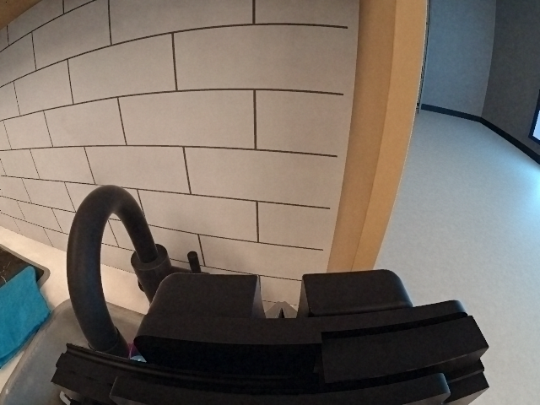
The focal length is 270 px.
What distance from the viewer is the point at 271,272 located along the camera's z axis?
0.22m

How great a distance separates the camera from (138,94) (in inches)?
6.06

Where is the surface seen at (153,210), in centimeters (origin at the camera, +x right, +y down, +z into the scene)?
(-9.5, 0.7, 20.7)

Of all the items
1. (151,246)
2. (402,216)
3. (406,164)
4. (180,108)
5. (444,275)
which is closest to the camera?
(180,108)

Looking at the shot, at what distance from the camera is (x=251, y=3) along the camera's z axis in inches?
4.56

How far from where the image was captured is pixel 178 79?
0.478ft

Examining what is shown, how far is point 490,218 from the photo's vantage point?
1.22 m

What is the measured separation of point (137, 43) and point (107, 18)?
0.03 m

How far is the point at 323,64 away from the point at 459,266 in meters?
1.19

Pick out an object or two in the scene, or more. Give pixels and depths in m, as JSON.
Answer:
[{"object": "tap lever", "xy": [192, 261], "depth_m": 0.184}]

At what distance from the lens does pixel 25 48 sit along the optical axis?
14.0 centimetres

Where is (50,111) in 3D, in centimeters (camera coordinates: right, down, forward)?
(-19.3, -8.0, 17.2)

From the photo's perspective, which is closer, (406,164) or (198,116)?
(198,116)

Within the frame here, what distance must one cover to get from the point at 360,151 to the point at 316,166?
57mm

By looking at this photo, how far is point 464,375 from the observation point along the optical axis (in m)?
0.03

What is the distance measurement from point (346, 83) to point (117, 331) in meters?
0.17

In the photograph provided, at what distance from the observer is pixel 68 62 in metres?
0.15

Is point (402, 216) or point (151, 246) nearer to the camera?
point (151, 246)
